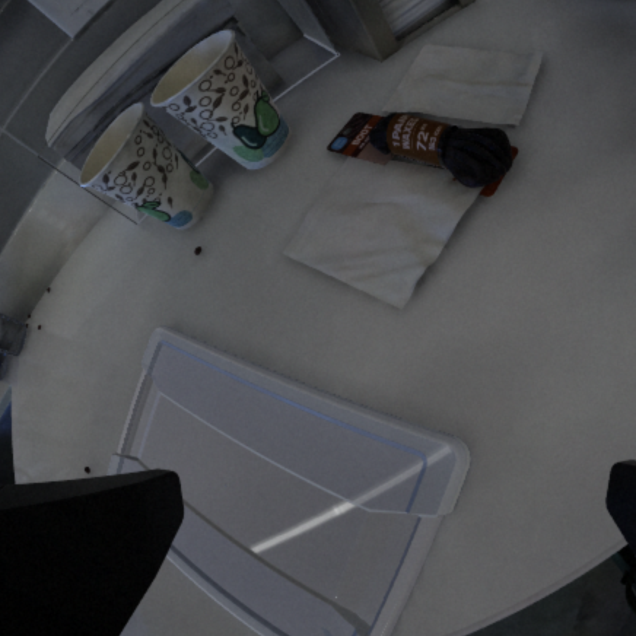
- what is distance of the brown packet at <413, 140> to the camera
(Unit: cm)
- 23.4 centimetres
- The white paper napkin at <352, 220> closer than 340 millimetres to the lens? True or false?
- true
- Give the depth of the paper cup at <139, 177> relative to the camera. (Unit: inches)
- 11.5 inches
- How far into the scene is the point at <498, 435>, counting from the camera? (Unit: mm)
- 176 millimetres
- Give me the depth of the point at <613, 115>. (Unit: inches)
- 7.5 inches
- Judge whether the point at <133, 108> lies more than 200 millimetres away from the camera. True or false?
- true
